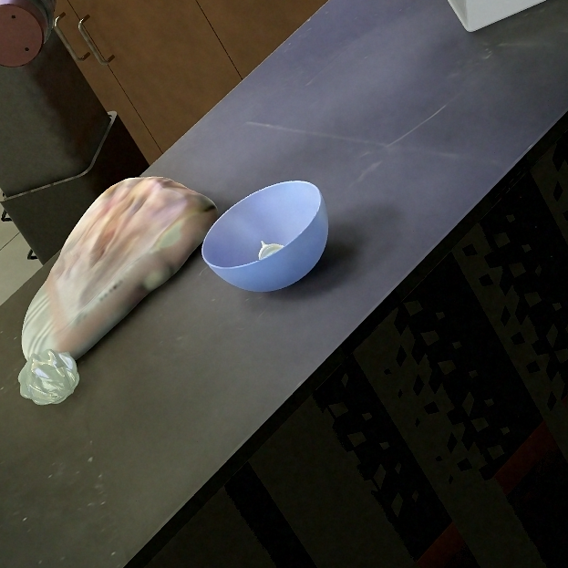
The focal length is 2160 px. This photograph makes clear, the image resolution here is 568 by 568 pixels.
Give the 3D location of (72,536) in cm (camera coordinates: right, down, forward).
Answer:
(-22.0, 26.2, 224.1)

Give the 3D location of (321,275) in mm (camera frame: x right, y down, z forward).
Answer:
(42, -9, 2411)

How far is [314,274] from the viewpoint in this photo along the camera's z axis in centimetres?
241.9

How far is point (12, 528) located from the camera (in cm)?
230.7

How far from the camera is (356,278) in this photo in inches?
93.36

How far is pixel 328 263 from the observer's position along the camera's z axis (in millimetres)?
2424

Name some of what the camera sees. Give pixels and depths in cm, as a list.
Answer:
- clear plastic box (494, 1): 266.6 cm
- blue plastic bowl (236, 242): 248.4 cm

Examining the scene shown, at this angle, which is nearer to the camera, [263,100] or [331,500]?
[331,500]

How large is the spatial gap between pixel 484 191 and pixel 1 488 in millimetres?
626

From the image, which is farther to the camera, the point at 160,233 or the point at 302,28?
the point at 302,28

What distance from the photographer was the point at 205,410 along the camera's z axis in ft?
7.572

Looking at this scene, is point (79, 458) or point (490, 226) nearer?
point (79, 458)

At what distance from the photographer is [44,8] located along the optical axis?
7.979 ft

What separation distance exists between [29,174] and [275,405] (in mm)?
862

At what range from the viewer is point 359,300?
2334mm

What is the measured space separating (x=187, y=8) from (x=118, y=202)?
1.328m

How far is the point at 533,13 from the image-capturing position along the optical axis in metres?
2.658

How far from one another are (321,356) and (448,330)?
0.841 meters
